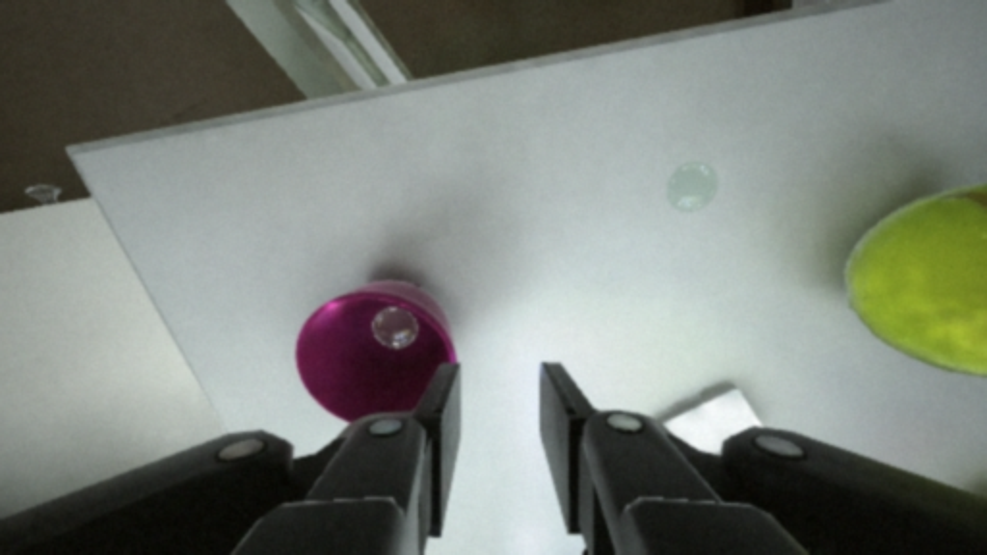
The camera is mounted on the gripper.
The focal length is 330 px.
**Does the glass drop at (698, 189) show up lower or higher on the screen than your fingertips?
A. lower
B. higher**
B

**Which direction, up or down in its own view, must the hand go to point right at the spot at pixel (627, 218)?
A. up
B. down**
A

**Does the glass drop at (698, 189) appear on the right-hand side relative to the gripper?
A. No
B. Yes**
B

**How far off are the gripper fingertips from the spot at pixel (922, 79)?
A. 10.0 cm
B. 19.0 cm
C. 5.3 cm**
B

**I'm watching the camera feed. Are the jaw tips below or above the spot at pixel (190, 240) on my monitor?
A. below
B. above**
A

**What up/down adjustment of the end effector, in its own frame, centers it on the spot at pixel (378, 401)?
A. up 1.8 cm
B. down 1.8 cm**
B

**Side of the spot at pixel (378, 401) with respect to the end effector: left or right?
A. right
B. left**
B

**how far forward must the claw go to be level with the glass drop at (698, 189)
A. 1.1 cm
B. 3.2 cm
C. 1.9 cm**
B

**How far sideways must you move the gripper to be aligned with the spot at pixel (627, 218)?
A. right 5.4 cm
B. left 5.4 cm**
A

